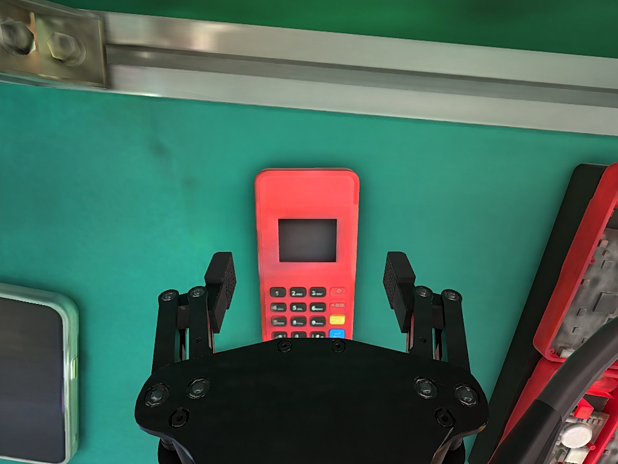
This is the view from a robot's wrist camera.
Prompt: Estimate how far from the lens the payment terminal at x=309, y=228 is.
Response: ~0.196 metres.

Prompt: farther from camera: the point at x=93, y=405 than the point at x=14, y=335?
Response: Yep.

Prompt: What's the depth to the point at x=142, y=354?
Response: ~0.235 metres.

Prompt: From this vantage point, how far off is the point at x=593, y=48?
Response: ~0.183 metres.

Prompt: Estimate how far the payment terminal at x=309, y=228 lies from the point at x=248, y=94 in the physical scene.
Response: ~0.085 metres.

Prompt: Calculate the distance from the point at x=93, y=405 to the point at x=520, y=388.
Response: ~0.320 metres.

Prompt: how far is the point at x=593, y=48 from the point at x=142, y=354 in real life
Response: ~0.353 metres.

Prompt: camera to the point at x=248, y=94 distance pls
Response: ~0.180 metres.

